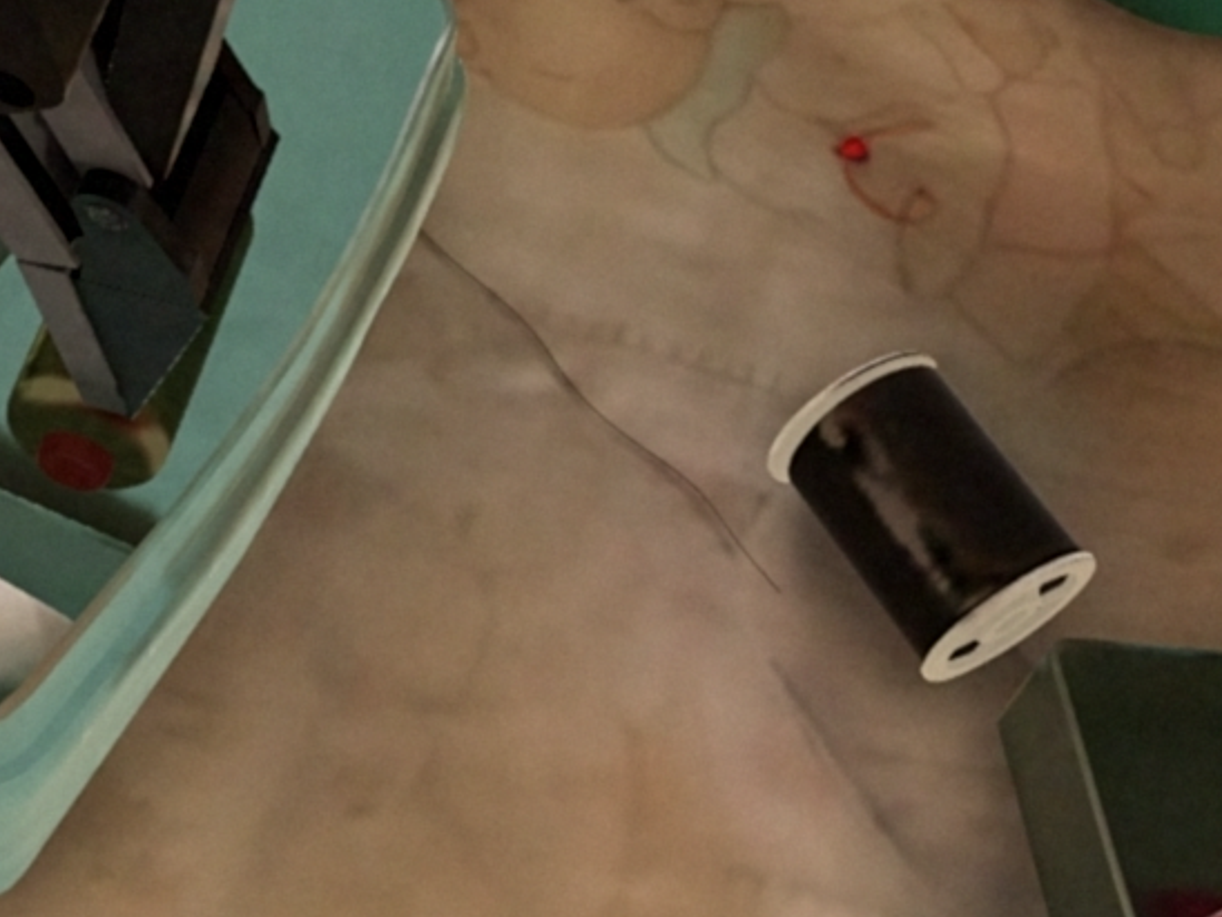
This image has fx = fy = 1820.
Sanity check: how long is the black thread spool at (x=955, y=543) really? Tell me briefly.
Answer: Somewhere around 0.055 m.
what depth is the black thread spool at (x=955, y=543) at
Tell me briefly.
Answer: Close to 0.283 m.
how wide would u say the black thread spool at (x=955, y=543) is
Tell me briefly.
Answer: 0.031 m
